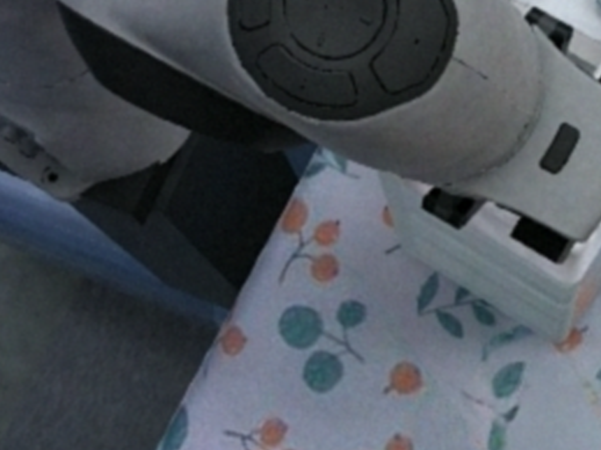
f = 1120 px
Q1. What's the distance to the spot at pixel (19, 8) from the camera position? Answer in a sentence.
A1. It's about 67.1 centimeters away.

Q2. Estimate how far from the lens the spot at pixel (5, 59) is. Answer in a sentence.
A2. The depth is 74.3 centimeters.

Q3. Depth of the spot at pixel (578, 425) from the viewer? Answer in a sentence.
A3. I'd estimate 81.0 centimeters.

